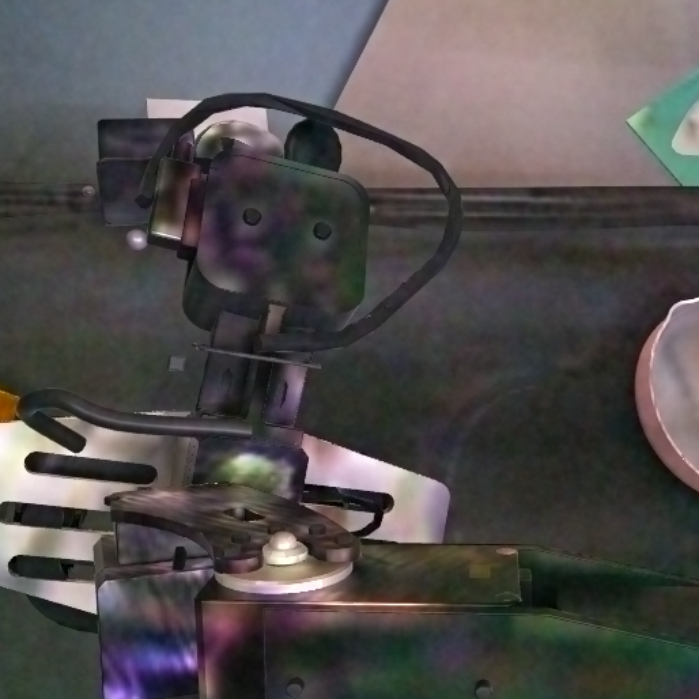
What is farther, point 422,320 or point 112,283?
point 422,320

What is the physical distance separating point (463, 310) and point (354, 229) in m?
0.26

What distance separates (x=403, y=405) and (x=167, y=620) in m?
0.30

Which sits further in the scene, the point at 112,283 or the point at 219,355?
the point at 112,283

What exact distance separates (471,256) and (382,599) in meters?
0.39

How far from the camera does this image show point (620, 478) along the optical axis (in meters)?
0.53

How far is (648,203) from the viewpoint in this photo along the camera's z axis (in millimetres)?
598

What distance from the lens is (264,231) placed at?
0.28 m

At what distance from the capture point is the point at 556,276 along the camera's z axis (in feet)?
1.85

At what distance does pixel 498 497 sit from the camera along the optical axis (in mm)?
509

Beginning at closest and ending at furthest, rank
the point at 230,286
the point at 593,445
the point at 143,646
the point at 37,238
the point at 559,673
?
the point at 559,673 < the point at 143,646 < the point at 230,286 < the point at 37,238 < the point at 593,445

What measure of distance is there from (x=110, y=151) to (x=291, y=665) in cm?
33.9

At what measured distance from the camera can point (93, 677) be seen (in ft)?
1.42

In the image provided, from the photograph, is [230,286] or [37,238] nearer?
[230,286]

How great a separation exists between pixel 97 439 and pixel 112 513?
7.2cm

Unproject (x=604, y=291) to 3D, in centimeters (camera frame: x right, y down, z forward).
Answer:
(14.3, -3.2, 56.7)

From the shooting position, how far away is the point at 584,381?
544 mm

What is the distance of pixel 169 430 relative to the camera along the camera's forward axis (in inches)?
10.11

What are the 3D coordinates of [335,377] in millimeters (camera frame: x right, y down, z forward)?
(-7, 14, 509)

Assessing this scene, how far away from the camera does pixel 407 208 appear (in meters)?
0.56

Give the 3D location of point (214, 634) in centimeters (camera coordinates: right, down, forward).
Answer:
(-2.4, 5.1, 18.0)

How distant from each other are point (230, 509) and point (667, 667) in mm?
99

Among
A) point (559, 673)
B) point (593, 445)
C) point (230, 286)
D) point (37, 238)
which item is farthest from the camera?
point (593, 445)
